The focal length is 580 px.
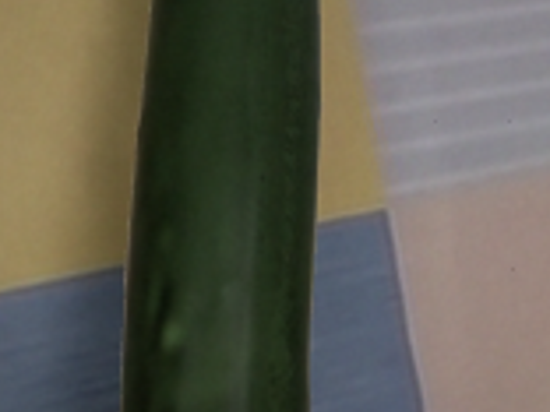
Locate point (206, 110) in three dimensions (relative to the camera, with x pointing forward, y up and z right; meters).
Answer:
(0.092, 0.015, -0.012)

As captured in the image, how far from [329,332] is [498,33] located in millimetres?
119

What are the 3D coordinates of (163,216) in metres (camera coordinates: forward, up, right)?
(0.089, -0.002, -0.018)

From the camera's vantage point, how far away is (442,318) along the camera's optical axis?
19.8 centimetres

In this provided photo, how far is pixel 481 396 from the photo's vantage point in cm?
20.2

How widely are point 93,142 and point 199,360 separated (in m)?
0.101

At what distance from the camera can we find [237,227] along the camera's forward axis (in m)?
0.088

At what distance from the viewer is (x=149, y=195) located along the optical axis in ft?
0.301

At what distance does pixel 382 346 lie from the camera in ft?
0.626

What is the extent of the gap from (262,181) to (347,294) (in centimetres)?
10.6

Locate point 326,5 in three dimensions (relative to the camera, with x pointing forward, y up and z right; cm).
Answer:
(19.0, 6.3, 1.5)

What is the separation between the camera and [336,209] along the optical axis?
0.188 metres

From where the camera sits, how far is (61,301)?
0.160 meters

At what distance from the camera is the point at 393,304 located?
7.58 inches

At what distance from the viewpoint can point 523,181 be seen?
0.211 m
